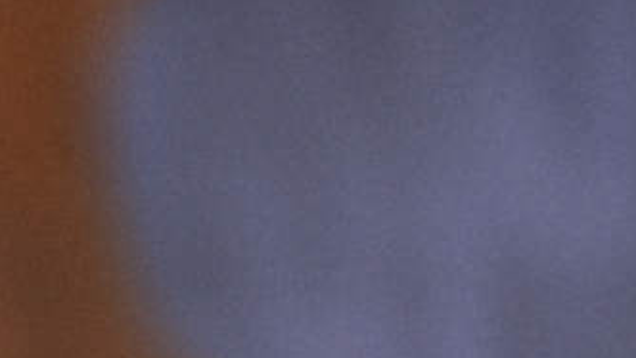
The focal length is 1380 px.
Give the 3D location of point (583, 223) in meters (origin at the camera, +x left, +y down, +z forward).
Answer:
(-0.020, 0.003, 0.102)

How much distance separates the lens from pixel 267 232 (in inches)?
3.90

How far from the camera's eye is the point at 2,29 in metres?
0.091

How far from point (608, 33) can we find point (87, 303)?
42 mm

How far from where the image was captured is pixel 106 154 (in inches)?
3.74

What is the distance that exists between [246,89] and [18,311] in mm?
23

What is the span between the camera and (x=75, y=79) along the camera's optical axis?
3.64 inches

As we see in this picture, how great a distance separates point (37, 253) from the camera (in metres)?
0.097

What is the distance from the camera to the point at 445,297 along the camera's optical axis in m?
0.103

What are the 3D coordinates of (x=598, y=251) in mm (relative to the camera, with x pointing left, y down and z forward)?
(-21, 6, 103)

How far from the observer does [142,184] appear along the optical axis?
0.096 meters

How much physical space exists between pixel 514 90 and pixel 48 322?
0.122 ft

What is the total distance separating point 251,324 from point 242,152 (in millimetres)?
14

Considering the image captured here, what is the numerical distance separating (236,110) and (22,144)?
0.048 feet

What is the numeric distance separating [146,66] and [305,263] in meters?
0.019

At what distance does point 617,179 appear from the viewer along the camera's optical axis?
101mm

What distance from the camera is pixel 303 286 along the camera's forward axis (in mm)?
101

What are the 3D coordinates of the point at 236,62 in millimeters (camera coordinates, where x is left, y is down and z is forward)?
(5, -8, 93)
